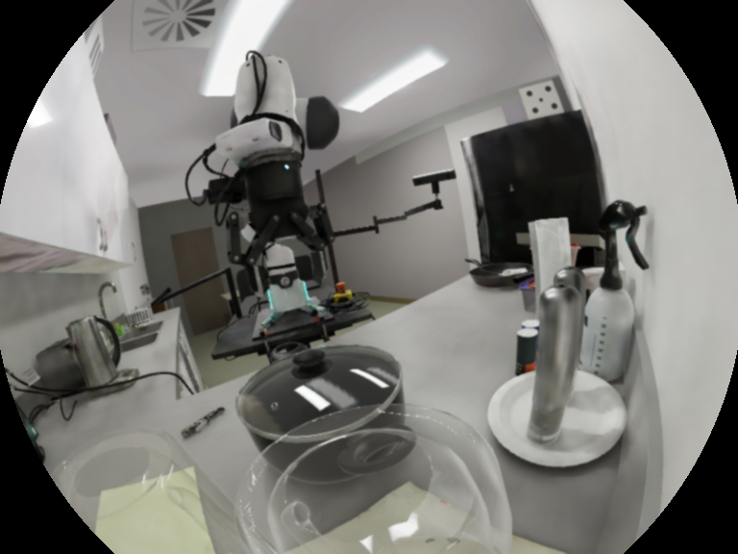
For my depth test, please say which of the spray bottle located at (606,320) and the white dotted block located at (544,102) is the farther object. the white dotted block
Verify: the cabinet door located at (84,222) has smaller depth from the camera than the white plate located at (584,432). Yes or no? no
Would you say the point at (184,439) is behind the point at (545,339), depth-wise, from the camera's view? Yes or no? yes
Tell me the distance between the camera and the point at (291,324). 90.3 centimetres
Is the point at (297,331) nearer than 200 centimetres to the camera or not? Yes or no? yes
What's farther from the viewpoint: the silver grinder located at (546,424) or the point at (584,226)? the point at (584,226)
